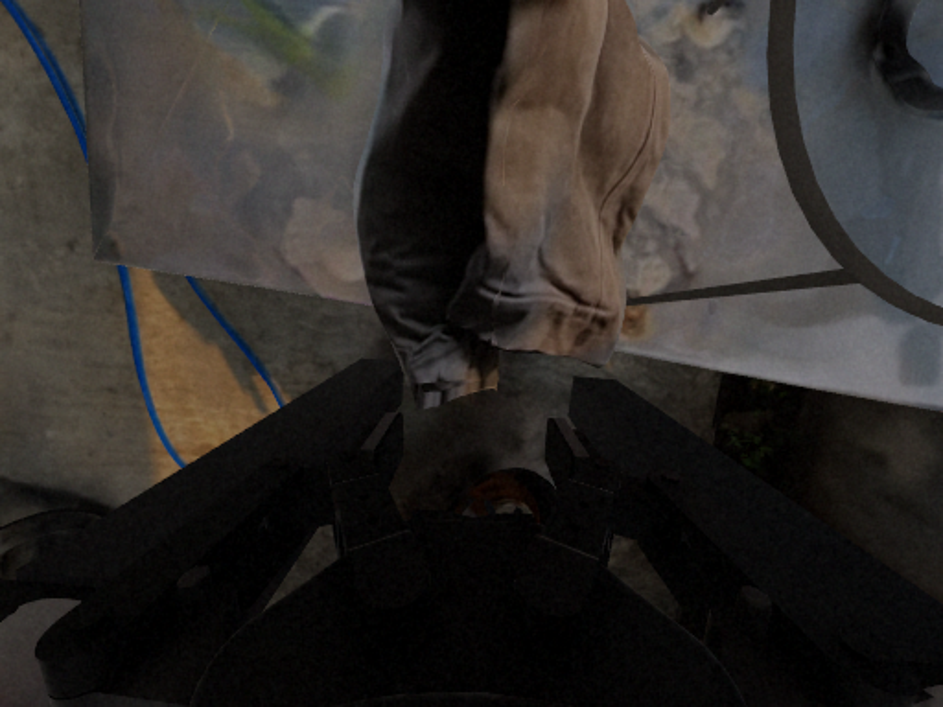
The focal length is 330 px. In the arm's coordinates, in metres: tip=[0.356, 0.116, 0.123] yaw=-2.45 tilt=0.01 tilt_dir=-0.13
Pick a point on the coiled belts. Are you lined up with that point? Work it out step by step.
Coiled belts: pixel (886, 61)
Going straight down, the gripper lands at: (476, 388)
Gap right in the image ≈ 0.219 m
Gap up in the image ≈ 0.194 m
Image right, in the arm's axes = (cos(yaw), sin(yaw)) = (cos(-2.45), sin(-2.45)) = (-0.770, -0.638)
Image up, in the arm's axes = (-sin(yaw), cos(yaw)) = (0.638, -0.770)
Move = gap right * image right + gap up * image up = 0.219 * (-0.770, -0.638) + 0.194 * (0.638, -0.770) = (-0.045, -0.289) m
New position = tip + move = (0.356, 0.116) + (-0.045, -0.289) = (0.311, -0.173) m
Distance to move = sqrt((-0.045)^2 + (-0.289)^2) = 0.292 m
Lined up (within 0.02 m)? 0.292 >= 0.02, so no
